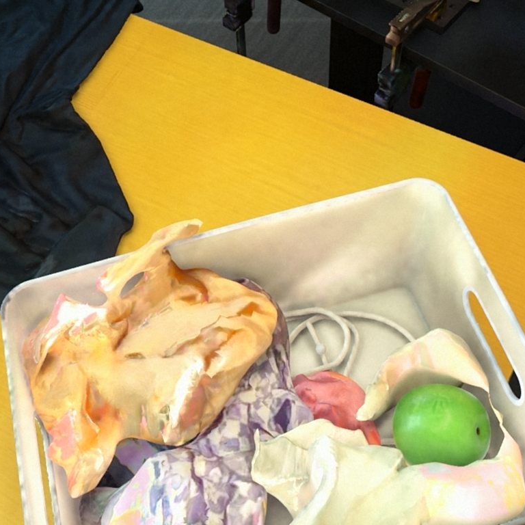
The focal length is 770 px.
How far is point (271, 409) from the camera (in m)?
0.66
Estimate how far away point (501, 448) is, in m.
0.61
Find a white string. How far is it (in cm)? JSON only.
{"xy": [333, 315], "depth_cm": 75.2}
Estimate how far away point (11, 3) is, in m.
1.04
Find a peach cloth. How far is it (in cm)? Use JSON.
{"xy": [205, 333], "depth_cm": 62.3}
